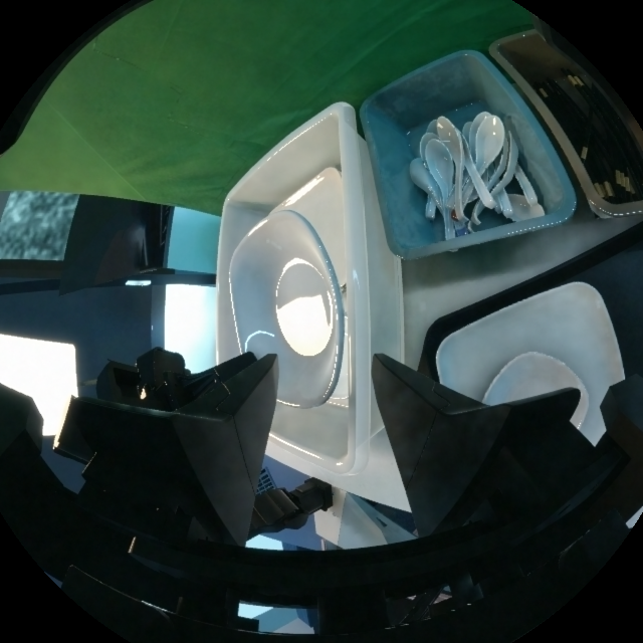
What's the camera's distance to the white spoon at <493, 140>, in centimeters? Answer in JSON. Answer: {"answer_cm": 21.9}
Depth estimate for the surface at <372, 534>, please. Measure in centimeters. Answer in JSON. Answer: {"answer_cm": 39.5}
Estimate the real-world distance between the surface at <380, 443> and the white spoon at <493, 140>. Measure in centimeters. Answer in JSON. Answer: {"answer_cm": 49.3}
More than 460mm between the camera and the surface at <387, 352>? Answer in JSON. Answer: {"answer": false}
